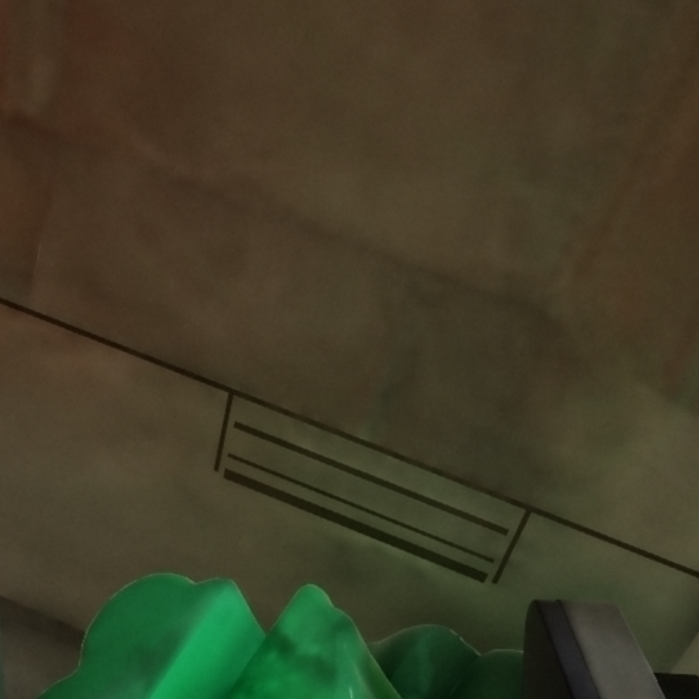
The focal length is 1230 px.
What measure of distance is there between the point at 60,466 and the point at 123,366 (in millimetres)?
22

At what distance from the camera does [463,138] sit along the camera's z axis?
0.374 feet

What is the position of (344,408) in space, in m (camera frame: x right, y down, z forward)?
(-0.001, 0.006, 0.131)

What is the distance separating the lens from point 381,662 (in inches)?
4.83

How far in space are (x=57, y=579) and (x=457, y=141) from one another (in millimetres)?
87

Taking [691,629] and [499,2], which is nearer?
[499,2]

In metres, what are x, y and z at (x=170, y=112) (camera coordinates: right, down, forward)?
(-0.018, -0.023, 0.122)

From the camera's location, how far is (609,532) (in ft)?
0.42

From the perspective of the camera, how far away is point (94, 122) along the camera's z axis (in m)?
0.13

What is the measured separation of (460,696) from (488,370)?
0.03 meters

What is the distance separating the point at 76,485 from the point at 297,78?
63 millimetres

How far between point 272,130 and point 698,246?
41 millimetres

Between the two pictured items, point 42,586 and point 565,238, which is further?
point 42,586

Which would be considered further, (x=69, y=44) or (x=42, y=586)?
(x=42, y=586)

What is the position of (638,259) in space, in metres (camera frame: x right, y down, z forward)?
(0.026, -0.008, 0.113)

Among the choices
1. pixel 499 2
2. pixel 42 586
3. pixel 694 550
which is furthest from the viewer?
pixel 42 586

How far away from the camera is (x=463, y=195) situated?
11.7cm

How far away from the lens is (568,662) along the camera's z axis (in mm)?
84

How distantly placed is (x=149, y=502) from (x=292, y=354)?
1.26 inches

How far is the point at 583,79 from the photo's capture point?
0.351ft

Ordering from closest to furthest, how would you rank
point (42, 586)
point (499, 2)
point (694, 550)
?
point (499, 2)
point (694, 550)
point (42, 586)

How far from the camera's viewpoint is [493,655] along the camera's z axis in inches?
5.15

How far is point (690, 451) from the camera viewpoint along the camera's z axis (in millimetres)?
118
